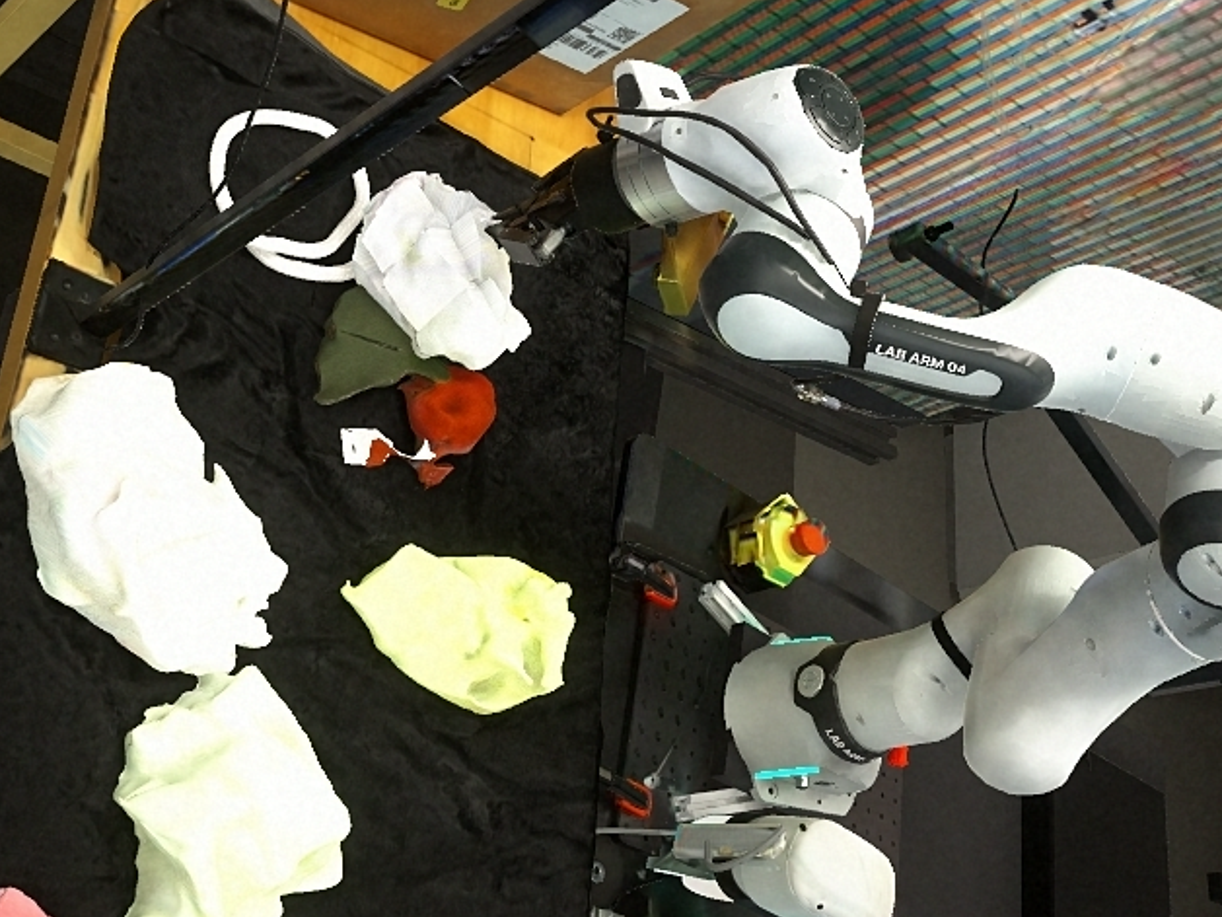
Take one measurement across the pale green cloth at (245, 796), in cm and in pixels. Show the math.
Physical span ≈ 14.5 cm
Endpoints: (121, 804), (334, 791)
Span in the image = √((334 - 121)² + (804 - 791)²) = 213 px
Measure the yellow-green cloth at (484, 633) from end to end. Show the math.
Physical span ≈ 17.5 cm
Endpoints: (360, 616), (565, 645)
Span in the image = √((565 - 360)² + (645 - 616)²) = 207 px
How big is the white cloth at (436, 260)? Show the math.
Physical span ≈ 19.0 cm
Endpoints: (380, 191), (511, 352)
Span in the image = √((511 - 380)² + (352 - 191)²) = 208 px
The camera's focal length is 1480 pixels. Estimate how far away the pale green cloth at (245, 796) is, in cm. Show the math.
Depth = focal length × physical span / span in the image = 1480 × 14.5 / 213 = 100.8 cm
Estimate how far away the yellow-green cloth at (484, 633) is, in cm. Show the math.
Depth = focal length × physical span / span in the image = 1480 × 17.5 / 207 = 125.1 cm
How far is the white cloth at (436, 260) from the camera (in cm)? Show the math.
Depth = focal length × physical span / span in the image = 1480 × 19.0 / 208 = 135.2 cm
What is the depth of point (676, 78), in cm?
119.0
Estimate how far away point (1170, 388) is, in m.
1.061
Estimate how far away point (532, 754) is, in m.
1.332
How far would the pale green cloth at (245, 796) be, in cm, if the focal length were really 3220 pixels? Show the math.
Depth = focal length × physical span / span in the image = 3220 × 14.5 / 213 = 219.2 cm
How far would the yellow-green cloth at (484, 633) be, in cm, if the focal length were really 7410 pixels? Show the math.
Depth = focal length × physical span / span in the image = 7410 × 17.5 / 207 = 626.4 cm
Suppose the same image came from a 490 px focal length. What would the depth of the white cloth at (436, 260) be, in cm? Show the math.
Depth = focal length × physical span / span in the image = 490 × 19.0 / 208 = 44.8 cm
